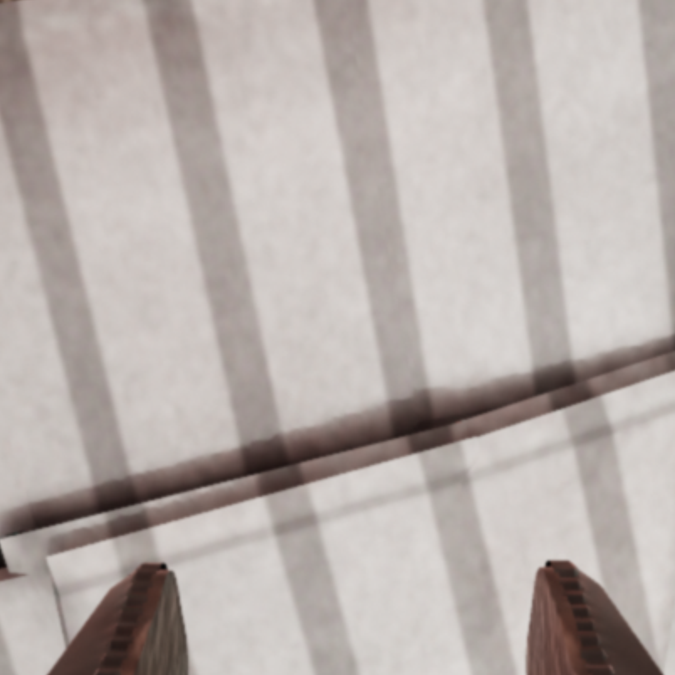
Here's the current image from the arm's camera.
Prompt: For this image, is the camera closer to the spot at (123, 630) or not, when compared with the spot at (358, 432)?
Response: Yes

Prompt: what depth is the spot at (304, 26) at
Answer in a sentence.
Response: The depth is 18 cm.

Prompt: Estimate how far the spot at (304, 26) lies from the spot at (123, 630) in the physical scene. Tell me briefly.
Response: Roughly 11 cm in a straight line.

